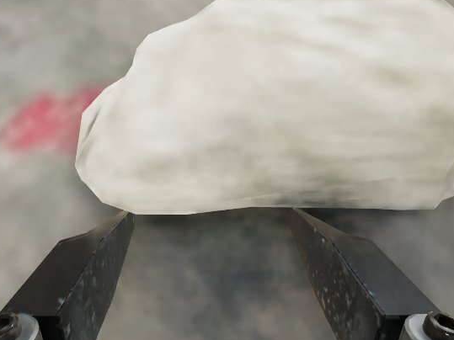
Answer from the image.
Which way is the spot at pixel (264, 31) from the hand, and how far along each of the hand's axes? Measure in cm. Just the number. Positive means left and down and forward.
(-1.7, -6.5, +0.8)

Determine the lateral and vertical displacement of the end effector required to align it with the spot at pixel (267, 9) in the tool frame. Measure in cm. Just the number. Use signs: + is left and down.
(-2.1, -7.4)

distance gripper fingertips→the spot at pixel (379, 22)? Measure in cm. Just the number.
9.4

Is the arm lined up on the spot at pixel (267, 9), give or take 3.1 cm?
No.

